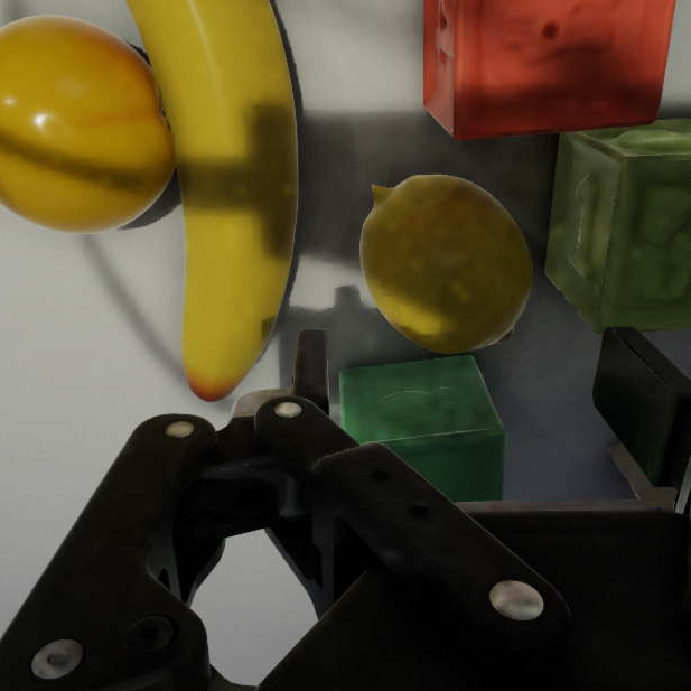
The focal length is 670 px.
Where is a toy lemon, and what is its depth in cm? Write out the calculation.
Location: (470, 280)
Edge pixels: (446, 174), (446, 353)
Span in pixels = 353 - 174 = 179 px
Actual span ~ 5.5 cm
Depth = focal length * actual span / span in pixels = 670 * 5.5 / 179 = 20.6 cm
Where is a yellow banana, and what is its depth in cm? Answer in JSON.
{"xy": [255, 203], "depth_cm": 20.2}
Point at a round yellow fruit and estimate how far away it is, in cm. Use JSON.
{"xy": [53, 157], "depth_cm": 17.8}
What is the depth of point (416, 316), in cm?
20.7
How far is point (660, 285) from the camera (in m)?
0.201
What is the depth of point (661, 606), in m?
0.080
